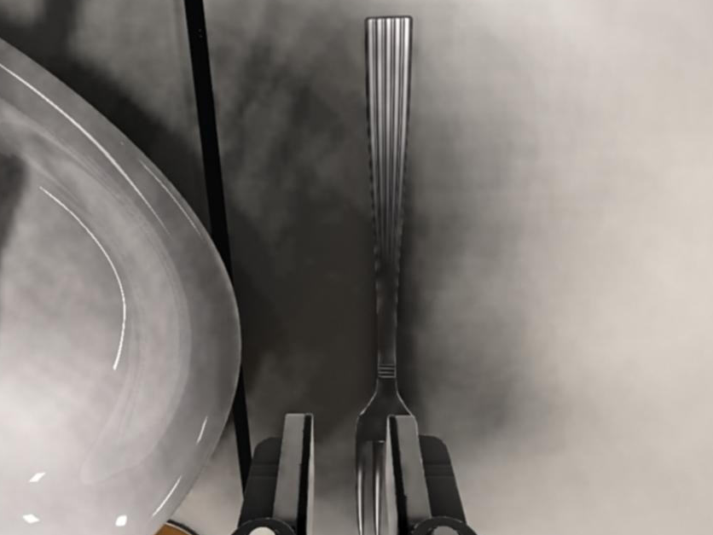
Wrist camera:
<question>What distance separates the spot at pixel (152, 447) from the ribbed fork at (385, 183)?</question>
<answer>~12.3cm</answer>
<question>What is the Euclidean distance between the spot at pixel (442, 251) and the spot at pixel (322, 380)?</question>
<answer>~6.9cm</answer>
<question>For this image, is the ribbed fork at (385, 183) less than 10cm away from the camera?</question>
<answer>no</answer>
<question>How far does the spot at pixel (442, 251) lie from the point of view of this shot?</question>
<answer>~19.5cm</answer>
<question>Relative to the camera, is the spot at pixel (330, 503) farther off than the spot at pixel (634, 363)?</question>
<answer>yes</answer>
